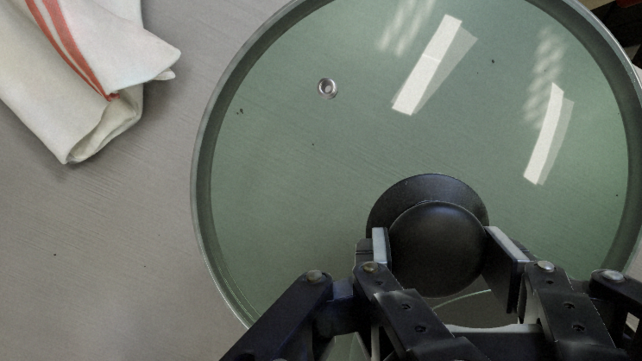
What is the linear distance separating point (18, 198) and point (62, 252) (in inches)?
2.46

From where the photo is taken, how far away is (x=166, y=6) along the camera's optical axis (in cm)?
31.6

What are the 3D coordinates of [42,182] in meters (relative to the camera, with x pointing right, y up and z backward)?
(-0.255, -0.004, -0.363)

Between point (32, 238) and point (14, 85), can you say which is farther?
point (32, 238)

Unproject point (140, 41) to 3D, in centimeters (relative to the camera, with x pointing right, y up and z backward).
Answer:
(-13.2, 10.2, -29.1)

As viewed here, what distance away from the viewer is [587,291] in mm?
104

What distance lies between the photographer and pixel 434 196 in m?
0.16

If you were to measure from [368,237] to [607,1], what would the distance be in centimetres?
136.6

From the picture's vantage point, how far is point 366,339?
0.11 m

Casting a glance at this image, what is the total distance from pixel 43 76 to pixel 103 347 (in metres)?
0.28

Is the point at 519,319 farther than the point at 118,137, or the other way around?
the point at 118,137

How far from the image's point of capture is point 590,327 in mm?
74

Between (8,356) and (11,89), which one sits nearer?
(11,89)

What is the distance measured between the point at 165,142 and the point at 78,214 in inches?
4.58

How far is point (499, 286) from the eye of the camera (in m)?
0.13

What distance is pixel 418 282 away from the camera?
0.484 ft

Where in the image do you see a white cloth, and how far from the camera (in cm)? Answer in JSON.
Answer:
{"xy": [86, 25], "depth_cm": 26.7}

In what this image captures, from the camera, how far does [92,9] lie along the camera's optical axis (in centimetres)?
27.6
